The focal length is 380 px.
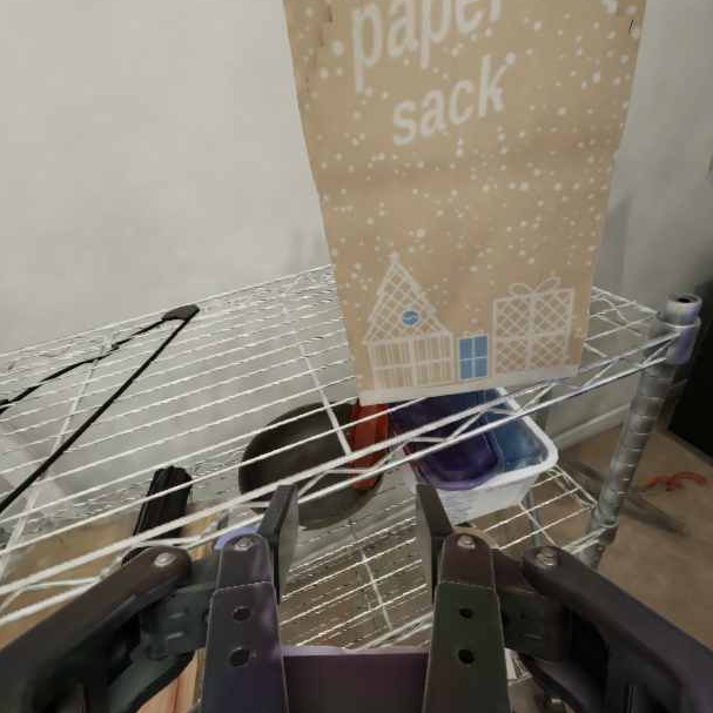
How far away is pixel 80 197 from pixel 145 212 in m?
0.083

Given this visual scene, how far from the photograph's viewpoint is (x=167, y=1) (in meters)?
0.492

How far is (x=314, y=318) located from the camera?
789 millimetres

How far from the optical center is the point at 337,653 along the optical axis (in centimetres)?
6.9

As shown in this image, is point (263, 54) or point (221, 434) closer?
point (263, 54)

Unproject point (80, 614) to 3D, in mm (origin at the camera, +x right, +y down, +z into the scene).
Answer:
(-54, 50, 73)

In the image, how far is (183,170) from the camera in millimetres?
584

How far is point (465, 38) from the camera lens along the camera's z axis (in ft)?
0.630

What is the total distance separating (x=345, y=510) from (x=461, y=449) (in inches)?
7.06

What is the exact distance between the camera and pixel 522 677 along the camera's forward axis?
731 mm

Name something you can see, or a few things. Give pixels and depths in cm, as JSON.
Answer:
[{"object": "wire rack", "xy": [681, 325], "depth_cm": 33.2}, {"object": "pole stand", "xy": [663, 518], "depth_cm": 109.5}, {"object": "black clothes hanger", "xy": [182, 313], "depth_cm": 52.8}, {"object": "white plastic basket", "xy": [483, 496], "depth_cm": 49.2}]

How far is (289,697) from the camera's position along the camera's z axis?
2.35 inches

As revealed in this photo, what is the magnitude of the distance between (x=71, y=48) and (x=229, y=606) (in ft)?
2.256

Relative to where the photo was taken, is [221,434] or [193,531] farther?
[221,434]

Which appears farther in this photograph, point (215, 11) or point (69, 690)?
point (215, 11)

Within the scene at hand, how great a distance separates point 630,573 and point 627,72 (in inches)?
51.35

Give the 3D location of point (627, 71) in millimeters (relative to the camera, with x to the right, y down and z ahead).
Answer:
(136, -143, 190)

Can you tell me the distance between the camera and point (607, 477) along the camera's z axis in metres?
0.469
